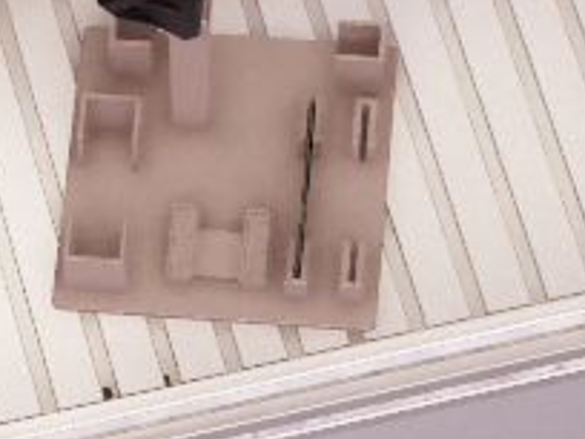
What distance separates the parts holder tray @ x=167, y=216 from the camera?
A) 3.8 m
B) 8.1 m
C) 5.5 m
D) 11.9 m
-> A) 3.8 m
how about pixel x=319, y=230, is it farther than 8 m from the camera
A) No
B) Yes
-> A) No
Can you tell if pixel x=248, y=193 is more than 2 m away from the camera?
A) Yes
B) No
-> A) Yes
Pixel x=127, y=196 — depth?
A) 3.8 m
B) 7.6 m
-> A) 3.8 m
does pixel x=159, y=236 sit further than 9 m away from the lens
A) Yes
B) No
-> B) No
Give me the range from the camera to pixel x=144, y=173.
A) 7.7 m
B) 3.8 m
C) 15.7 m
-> B) 3.8 m
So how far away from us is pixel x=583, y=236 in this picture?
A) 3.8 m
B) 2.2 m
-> A) 3.8 m
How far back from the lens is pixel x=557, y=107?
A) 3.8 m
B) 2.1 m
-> A) 3.8 m
